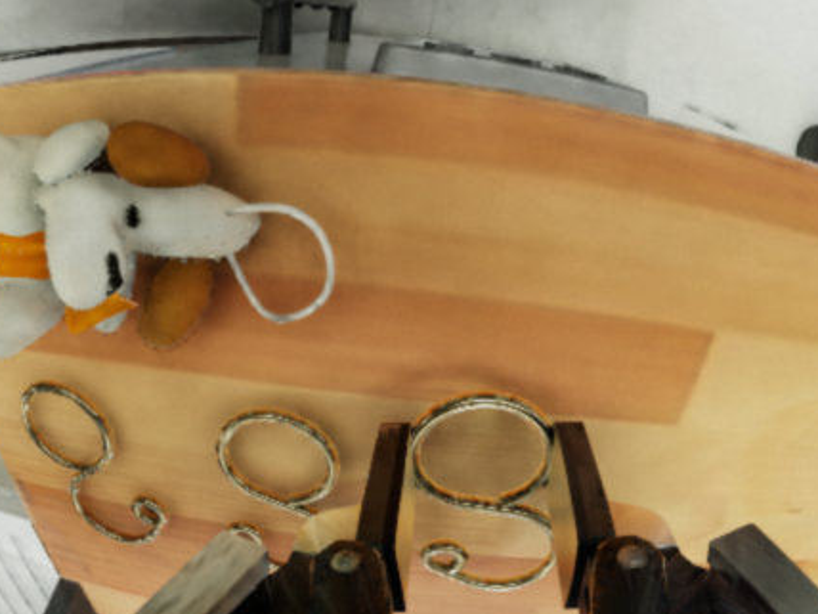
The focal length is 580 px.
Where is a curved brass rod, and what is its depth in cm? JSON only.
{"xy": [429, 563], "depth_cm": 15.2}
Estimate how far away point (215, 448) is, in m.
0.158
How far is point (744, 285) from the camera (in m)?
0.130
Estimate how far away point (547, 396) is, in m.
0.148
